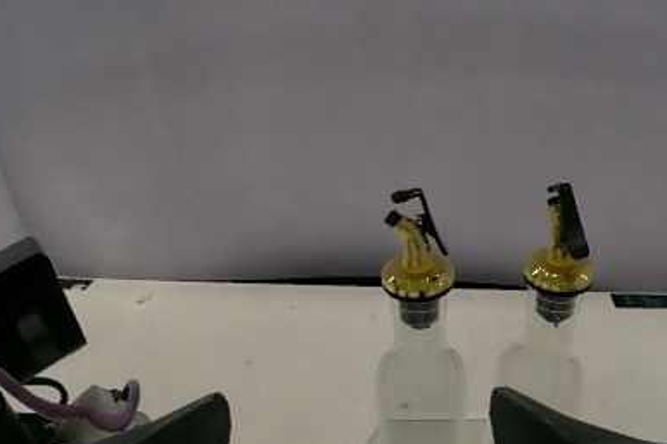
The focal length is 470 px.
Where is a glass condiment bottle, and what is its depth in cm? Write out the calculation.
Position in the image: (424, 441)
Opposite edges: (375, 410), (466, 410)
Apparent size = 466 - 375 = 91 px
True size ≈ 5.2 cm
Distance from the camera = focal length × true size / apparent size = 470 × 5.2 / 91 = 26.9 cm
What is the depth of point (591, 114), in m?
0.512
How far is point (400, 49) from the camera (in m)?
0.516
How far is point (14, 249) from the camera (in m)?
0.214
